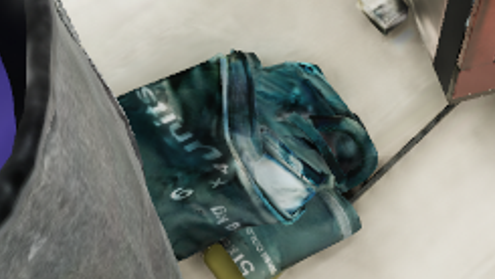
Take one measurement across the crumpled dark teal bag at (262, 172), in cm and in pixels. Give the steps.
Actual span ≈ 14.0 cm
Edges: (214, 56), (300, 262)
Span in pixels = √((300 − 214)² + (262 − 56)²) = 223 px
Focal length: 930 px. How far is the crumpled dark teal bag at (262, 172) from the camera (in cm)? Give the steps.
Distance = focal length × actual span ÷ span in pixels = 930 × 14.0 ÷ 223 = 58.4 cm
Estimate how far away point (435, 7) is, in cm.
58.6
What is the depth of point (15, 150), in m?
0.286
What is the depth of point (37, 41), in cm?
30.4
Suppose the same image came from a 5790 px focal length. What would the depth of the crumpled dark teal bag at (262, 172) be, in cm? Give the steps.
Distance = focal length × actual span ÷ span in pixels = 5790 × 14.0 ÷ 223 = 363.5 cm
